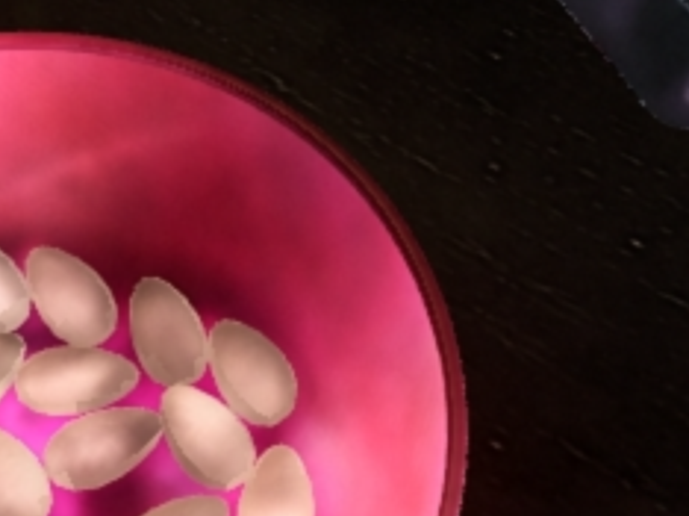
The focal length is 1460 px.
Determine the additional camera distance of point (672,140) over point (322,204).
Answer:
Around 4.8 cm
How far is point (228,455) from me, looking through this camera?
Answer:
Around 21.4 cm
What is the distance between the camera and point (534,160)?
Answer:
Around 25.9 cm
Does point (384,42) sit beyond the 36 cm mark from the camera?
Answer:
No
Quick check: how far is point (540,340) from point (534,160)?
Answer:
Around 3.6 cm
What's the camera depth reading for point (242,204)?
Answer:
Around 22.7 cm
Estimate the distance from the camera to point (540,340).
Answer:
Around 24.0 cm
